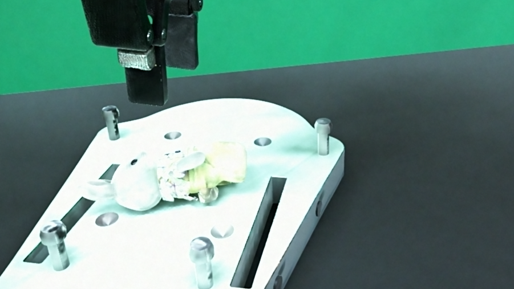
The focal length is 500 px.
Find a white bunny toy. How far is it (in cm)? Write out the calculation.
Pixel: (150, 175)
Endpoints: (76, 188), (246, 167)
Apparent size = √((246 - 76)² + (188 - 167)²) = 171 px
True size ≈ 9.4 cm
Depth = focal length · true size / apparent size = 500 · 9.4 / 171 = 27.5 cm
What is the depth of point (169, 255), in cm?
26.3
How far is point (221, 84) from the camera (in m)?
0.525
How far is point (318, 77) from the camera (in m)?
0.536
